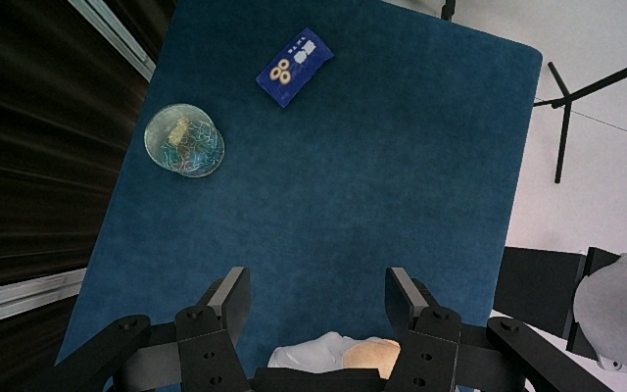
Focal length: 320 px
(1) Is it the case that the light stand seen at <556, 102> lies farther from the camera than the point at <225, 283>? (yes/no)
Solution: yes
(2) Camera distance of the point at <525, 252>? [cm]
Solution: 64.4
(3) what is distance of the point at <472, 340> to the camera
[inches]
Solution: 3.8
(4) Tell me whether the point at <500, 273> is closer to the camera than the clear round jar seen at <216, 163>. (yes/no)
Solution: no
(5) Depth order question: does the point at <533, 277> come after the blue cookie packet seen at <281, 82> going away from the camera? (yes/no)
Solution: yes
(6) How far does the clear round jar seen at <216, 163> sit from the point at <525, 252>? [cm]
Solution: 61.7
